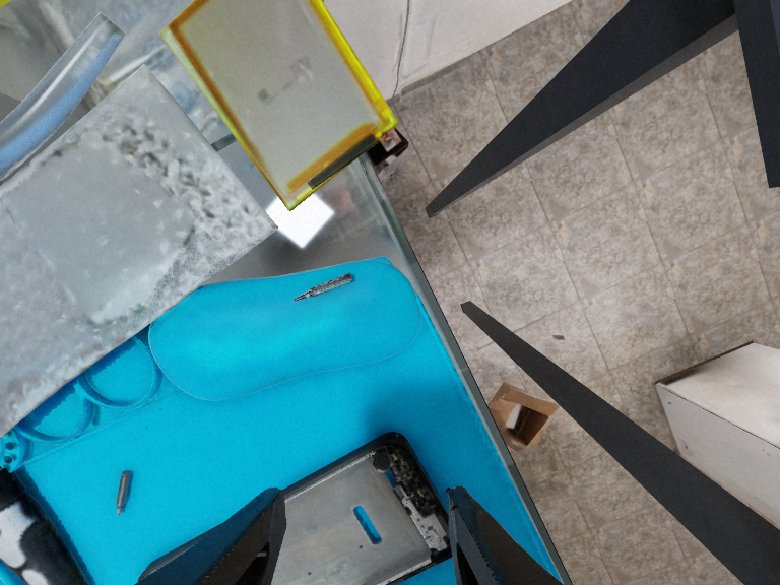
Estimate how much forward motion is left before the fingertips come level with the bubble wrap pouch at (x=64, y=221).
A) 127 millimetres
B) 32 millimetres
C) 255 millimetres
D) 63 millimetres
D)
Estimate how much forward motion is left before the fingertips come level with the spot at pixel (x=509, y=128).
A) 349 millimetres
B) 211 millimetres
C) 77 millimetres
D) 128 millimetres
A)
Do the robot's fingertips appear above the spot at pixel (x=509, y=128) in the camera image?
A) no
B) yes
A)
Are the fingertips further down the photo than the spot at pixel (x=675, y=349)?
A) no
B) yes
B)
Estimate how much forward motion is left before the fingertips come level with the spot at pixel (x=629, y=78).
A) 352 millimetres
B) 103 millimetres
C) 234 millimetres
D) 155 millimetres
D)
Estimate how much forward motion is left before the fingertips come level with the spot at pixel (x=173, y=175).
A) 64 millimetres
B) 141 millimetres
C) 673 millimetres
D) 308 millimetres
A)
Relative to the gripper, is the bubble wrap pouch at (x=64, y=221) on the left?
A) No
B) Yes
B)
